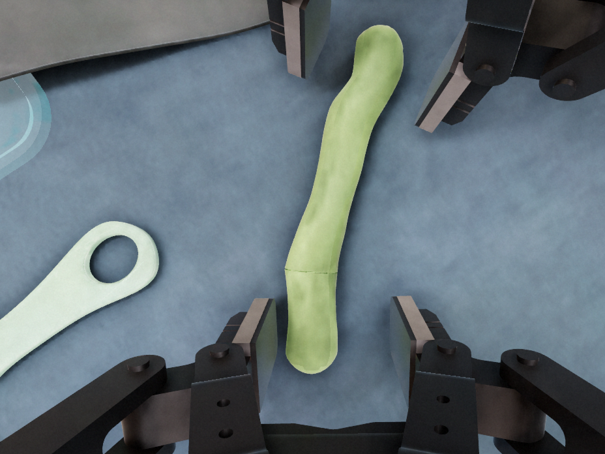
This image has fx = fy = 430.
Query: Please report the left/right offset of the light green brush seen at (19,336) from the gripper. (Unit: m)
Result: Best guess: 0.115 m to the left.
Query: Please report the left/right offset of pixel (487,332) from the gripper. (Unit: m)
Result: Best guess: 0.059 m to the right.
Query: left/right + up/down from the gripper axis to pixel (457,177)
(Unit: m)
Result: The gripper should go 0.048 m to the right and 0.050 m up.
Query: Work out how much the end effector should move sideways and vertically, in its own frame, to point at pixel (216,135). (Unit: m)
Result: The in-plane displacement from the gripper axis to pixel (216,135) amounts to 0.044 m to the left and 0.065 m up.
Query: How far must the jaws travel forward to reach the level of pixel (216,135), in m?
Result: Estimated 0.032 m.
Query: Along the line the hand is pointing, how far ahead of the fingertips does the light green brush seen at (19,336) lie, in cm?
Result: 0.6 cm ahead.
